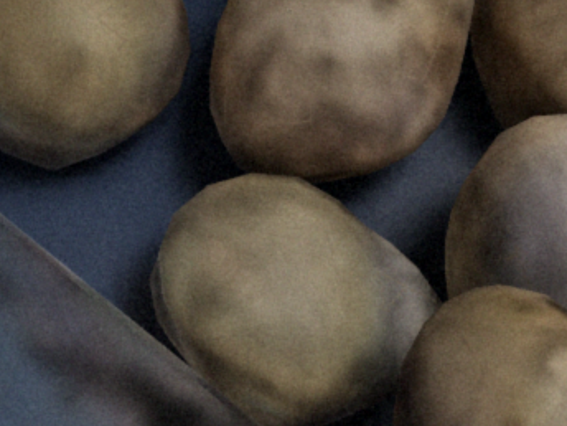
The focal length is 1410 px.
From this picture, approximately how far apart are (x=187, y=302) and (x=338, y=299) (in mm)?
24

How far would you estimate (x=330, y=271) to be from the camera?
22.4cm

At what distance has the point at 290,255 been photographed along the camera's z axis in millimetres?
223

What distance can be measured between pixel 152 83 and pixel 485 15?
0.198 ft

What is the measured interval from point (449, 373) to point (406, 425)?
0.035 ft

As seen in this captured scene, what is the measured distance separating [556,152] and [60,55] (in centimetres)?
8.5

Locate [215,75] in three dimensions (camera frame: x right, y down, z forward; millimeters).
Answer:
(-12, -24, 244)

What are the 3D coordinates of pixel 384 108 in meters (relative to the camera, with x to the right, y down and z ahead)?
(0.017, -0.017, 0.234)

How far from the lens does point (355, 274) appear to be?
22.7 cm

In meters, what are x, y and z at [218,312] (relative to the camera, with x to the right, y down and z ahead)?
(-0.010, 0.016, 0.222)

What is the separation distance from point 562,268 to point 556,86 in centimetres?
3.8

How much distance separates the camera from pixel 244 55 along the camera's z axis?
0.238 metres

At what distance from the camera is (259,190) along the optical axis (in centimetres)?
23.3

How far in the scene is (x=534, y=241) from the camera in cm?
21.2

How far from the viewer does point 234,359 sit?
0.223m

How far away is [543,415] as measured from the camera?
180 mm

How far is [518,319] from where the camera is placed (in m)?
0.188
